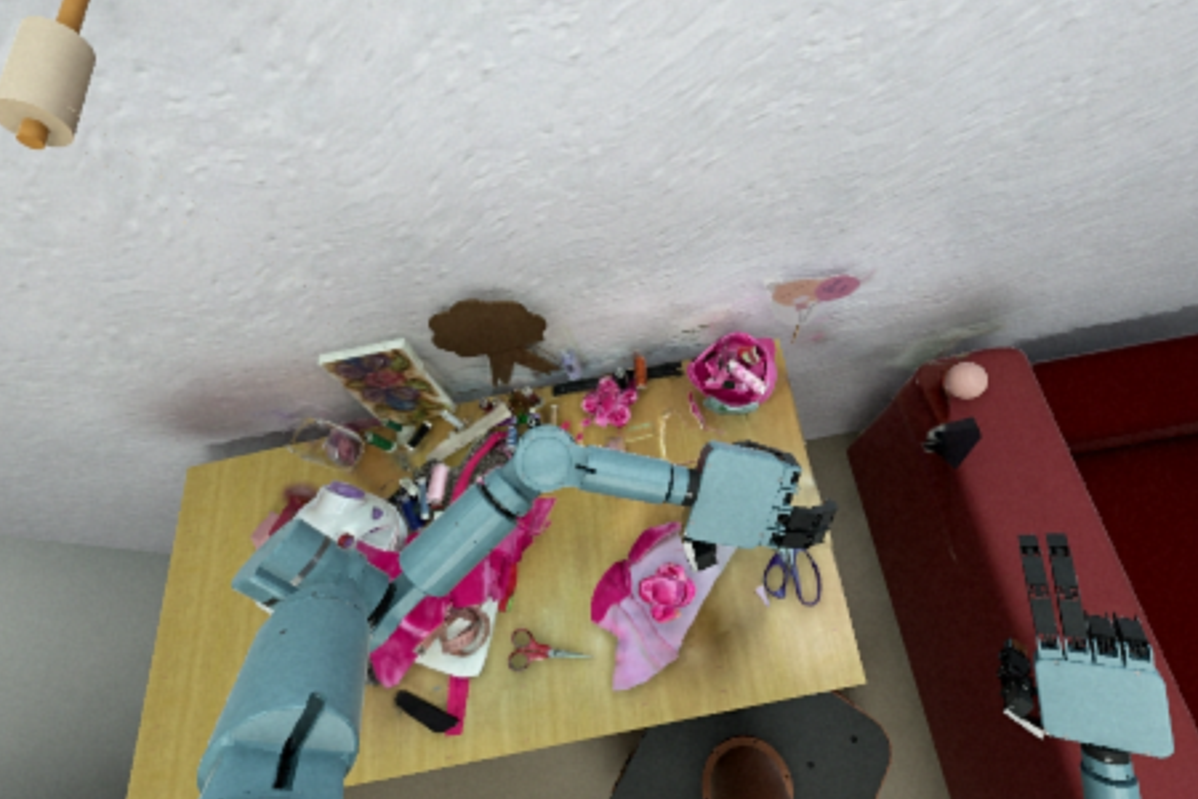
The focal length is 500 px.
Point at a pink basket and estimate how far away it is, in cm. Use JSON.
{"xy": [714, 392], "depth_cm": 73.1}
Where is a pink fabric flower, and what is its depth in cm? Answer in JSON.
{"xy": [650, 589], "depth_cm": 72.8}
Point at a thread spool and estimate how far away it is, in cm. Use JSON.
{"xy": [57, 97], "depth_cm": 22.5}
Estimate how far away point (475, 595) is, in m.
0.744
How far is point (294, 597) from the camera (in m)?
0.413
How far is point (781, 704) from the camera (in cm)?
110.5
